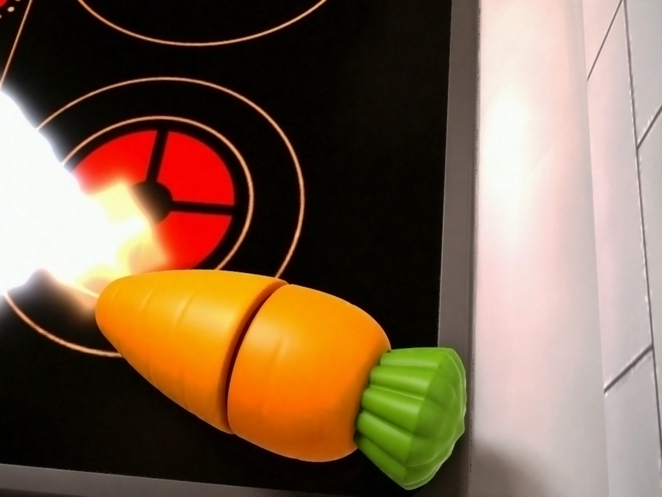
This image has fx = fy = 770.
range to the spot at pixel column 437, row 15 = 248 millimeters.
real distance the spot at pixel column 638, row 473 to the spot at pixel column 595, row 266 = 63 millimeters.
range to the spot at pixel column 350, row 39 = 245 millimeters.
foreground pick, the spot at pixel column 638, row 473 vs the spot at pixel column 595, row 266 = The spot at pixel column 638, row 473.
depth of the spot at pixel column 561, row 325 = 204 millimeters.
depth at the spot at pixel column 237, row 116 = 234 millimeters.
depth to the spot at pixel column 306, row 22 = 249 millimeters.
